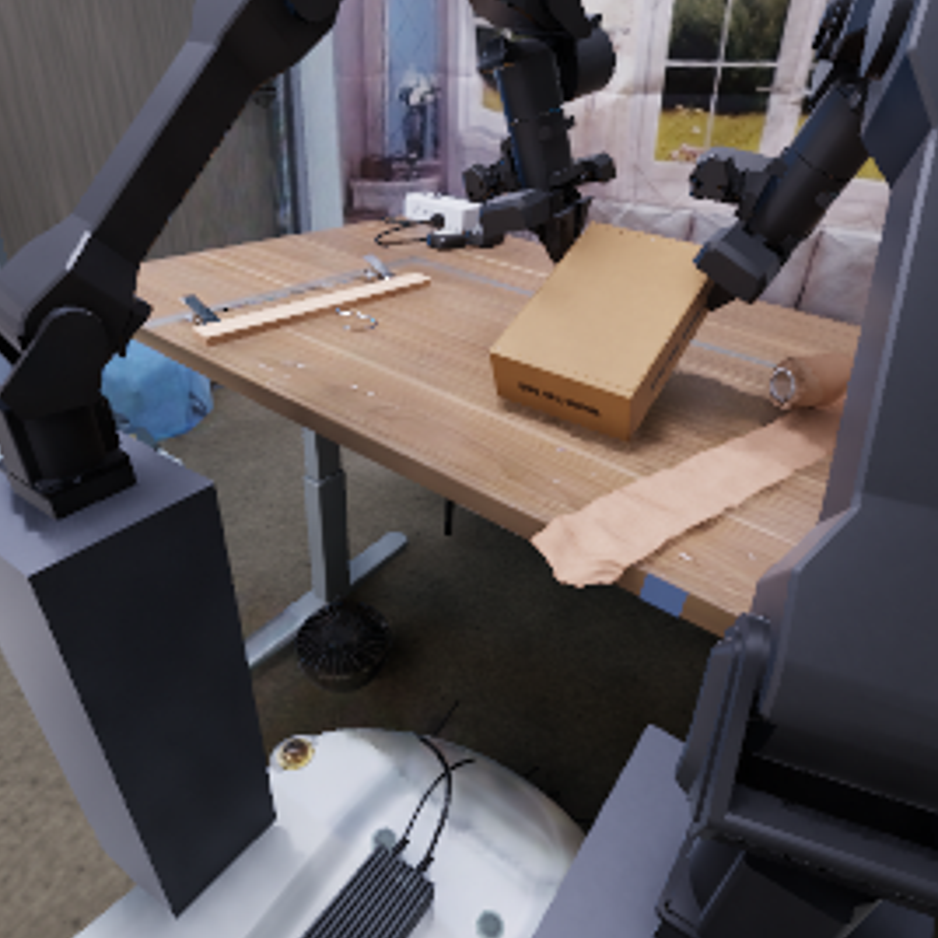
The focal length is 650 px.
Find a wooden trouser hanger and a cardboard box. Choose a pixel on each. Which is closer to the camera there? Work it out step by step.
Wooden trouser hanger: at (393, 285), depth ≈ 88.4 cm
Cardboard box: at (593, 306), depth ≈ 62.2 cm
Compare the depths: 62.2 < 88.4
Closer: cardboard box
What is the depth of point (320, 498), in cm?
137.3
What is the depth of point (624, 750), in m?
1.327
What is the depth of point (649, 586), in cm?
46.1
